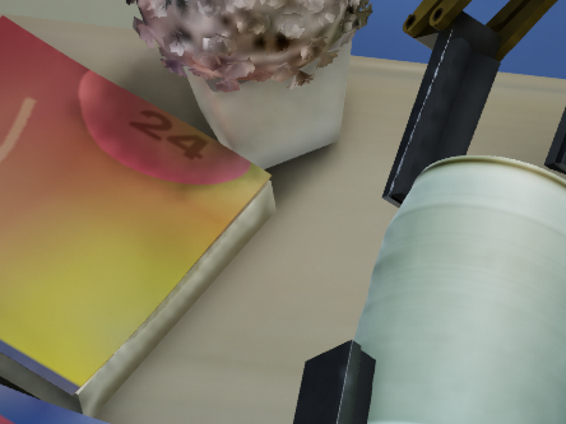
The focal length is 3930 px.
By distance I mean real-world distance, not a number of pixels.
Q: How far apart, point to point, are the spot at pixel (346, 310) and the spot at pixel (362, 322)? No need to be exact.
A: 2 ft
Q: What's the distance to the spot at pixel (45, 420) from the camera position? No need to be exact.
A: 6 ft
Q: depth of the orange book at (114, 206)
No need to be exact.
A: 6 ft
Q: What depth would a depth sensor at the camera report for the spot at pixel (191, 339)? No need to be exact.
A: 6 ft
